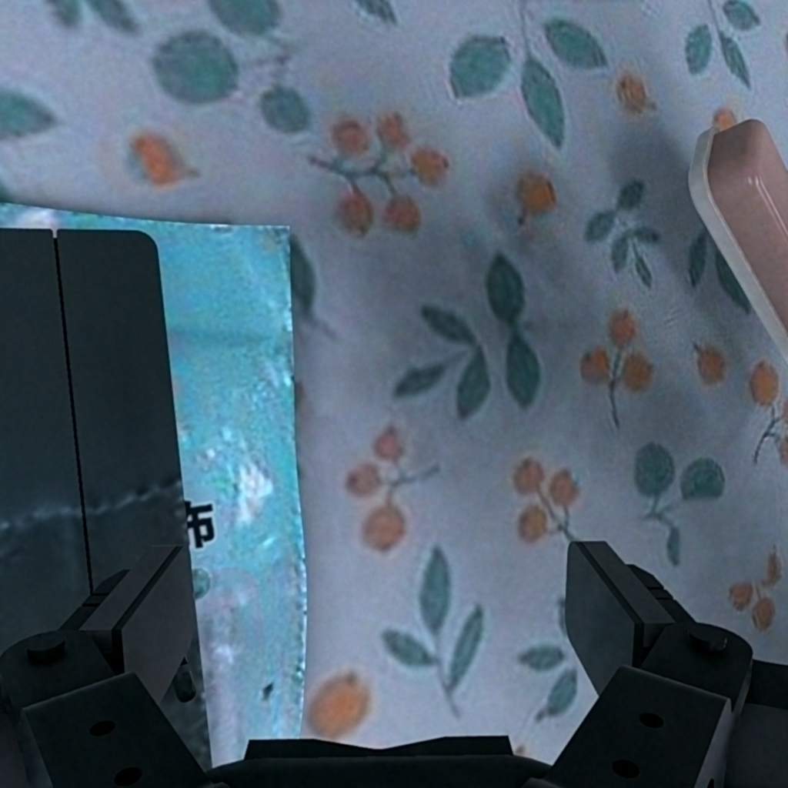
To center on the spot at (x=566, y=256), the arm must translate right.
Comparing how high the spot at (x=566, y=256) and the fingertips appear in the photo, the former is higher.
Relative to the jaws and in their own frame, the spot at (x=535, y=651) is 7.7 cm to the right, 11.8 cm down and 17.0 cm forward.
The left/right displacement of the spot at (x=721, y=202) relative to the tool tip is 13.8 cm to the right.
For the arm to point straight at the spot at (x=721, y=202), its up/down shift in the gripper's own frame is 9.5 cm up.
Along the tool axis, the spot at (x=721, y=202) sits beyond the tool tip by 14.2 cm.
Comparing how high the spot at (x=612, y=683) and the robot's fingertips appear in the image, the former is lower.
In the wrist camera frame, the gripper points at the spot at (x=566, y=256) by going up.
